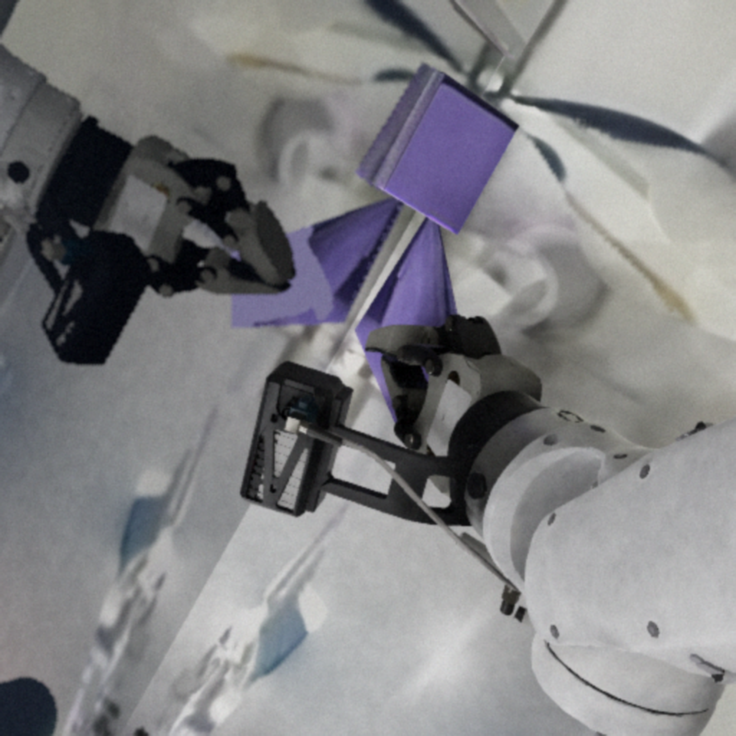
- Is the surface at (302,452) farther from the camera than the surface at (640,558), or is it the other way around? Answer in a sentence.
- The surface at (302,452) is the farther one.
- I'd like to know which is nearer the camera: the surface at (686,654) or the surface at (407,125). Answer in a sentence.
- The closer one is the surface at (686,654).
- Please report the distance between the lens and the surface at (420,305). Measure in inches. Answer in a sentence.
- It's roughly 25.9in from the lens.
